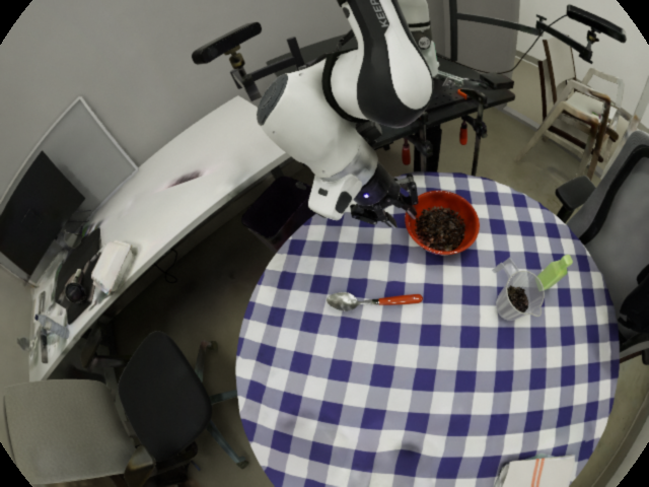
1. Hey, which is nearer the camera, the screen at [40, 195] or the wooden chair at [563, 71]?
the screen
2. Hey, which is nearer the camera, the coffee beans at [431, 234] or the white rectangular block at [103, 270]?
the coffee beans
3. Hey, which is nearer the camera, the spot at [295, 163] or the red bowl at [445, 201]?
the red bowl at [445, 201]
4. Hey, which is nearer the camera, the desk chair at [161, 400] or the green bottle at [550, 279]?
the green bottle
